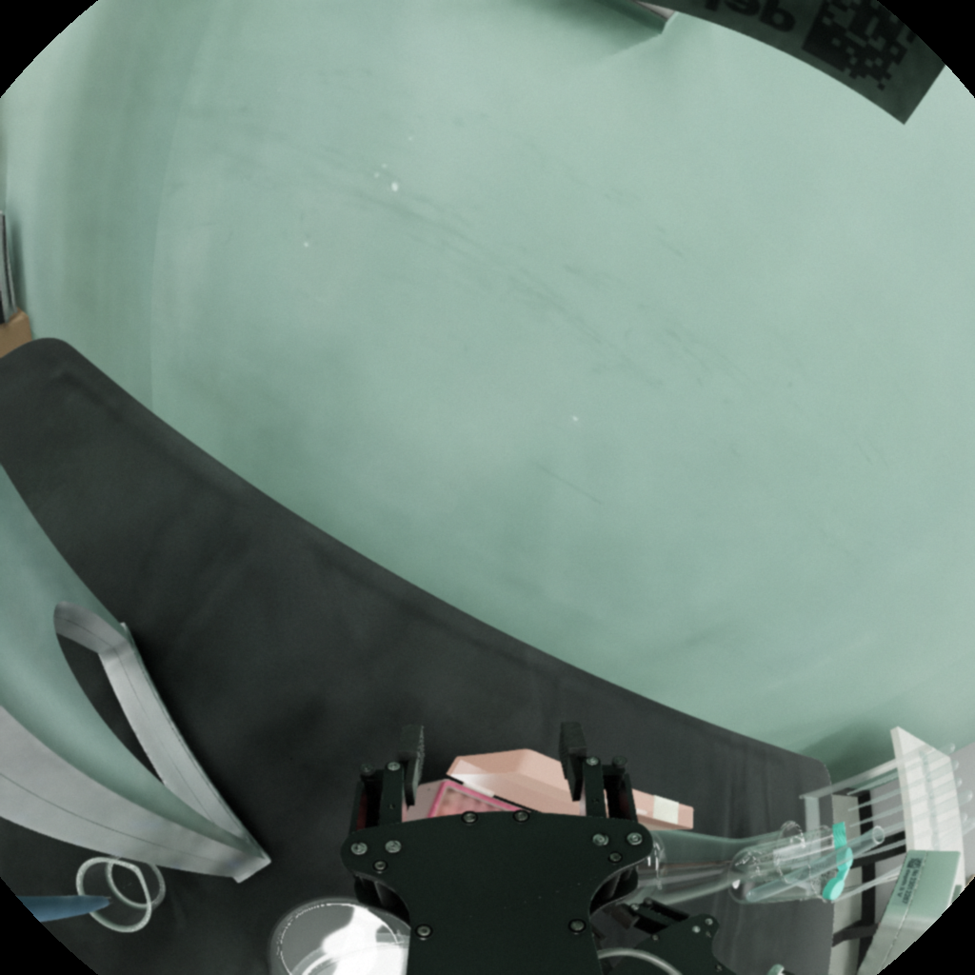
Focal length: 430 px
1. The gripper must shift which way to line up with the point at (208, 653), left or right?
Left
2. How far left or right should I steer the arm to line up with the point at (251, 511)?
Left by 17.7 centimeters
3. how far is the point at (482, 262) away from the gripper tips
42.9 centimeters
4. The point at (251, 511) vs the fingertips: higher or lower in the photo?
Higher
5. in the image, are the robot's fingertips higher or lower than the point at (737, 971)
Higher
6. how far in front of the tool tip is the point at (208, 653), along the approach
6.2 centimeters
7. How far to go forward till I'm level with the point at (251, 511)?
14.9 centimeters
